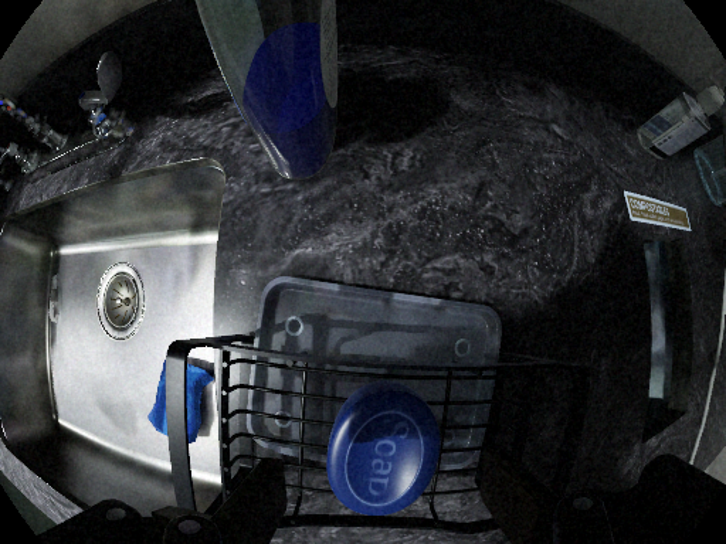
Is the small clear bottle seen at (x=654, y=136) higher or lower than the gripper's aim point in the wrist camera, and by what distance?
up by 0.25m
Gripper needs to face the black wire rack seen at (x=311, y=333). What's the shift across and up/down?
left by 0.04m; up by 0.04m
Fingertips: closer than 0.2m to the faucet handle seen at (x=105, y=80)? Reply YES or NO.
NO
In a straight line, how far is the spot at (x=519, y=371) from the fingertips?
~0.15m
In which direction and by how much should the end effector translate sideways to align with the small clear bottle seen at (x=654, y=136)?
right by 0.36m
